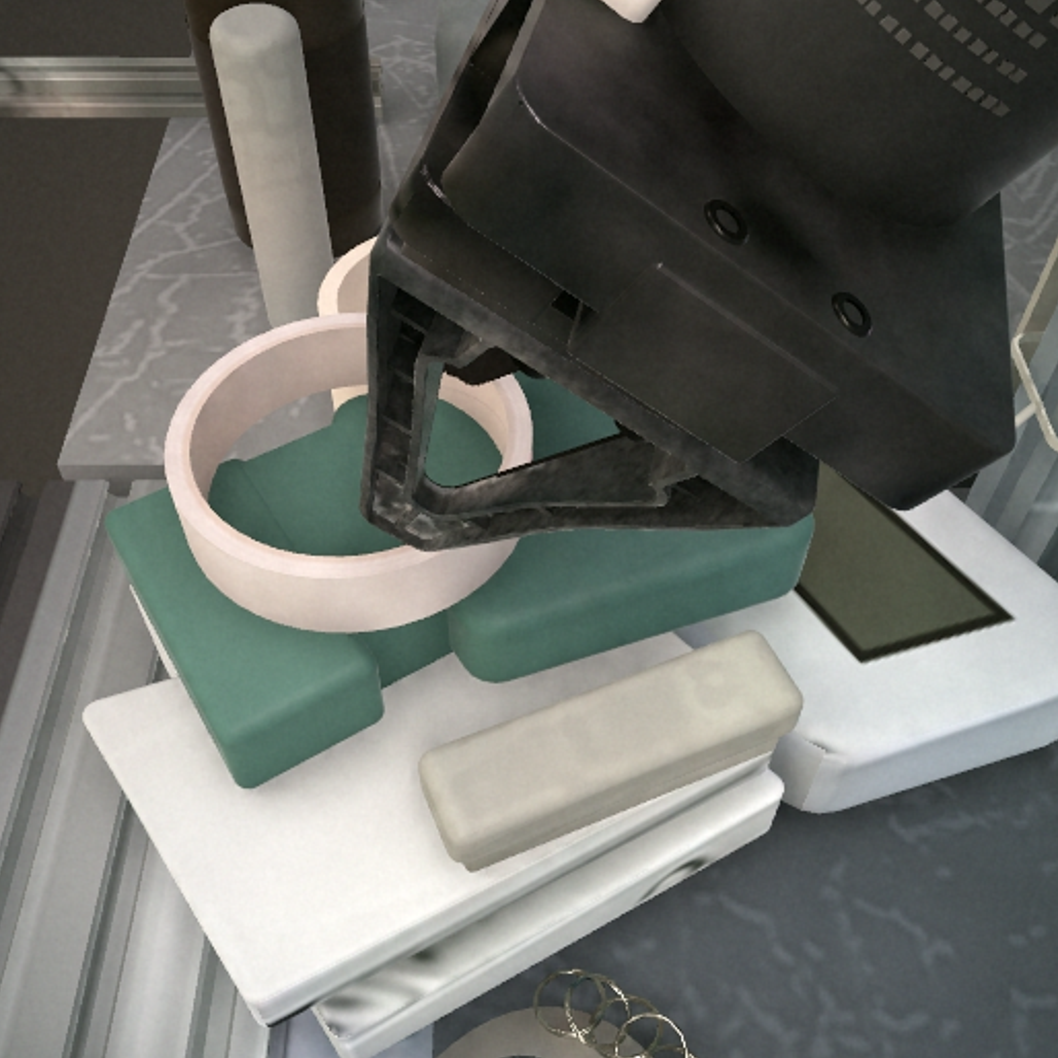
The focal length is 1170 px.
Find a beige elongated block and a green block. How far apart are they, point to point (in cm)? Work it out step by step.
Beige elongated block: pixel (521, 809), depth ≈ 24.8 cm
Green block: pixel (548, 604), depth ≈ 28.2 cm
Difference across the image ≈ 4.2 cm
Depth difference = 28.2 - 24.8 = 3.4 cm
Total distance = √(difference across the image² + depth difference²) = √(4.2² + 3.4²) = 5.4 cm
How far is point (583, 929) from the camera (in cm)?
29.7
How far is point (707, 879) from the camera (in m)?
0.31
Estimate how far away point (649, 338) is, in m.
0.12
